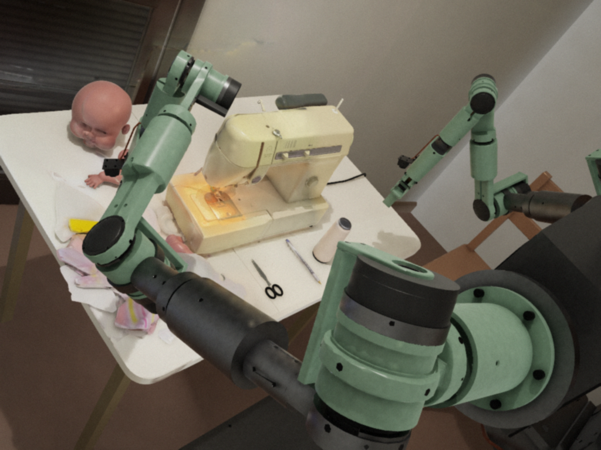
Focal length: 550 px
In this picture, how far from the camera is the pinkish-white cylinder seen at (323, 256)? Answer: 1.35 metres.
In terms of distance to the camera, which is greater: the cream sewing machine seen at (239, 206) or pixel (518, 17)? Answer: Pixel (518, 17).
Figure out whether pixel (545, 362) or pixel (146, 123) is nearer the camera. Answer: Pixel (545, 362).
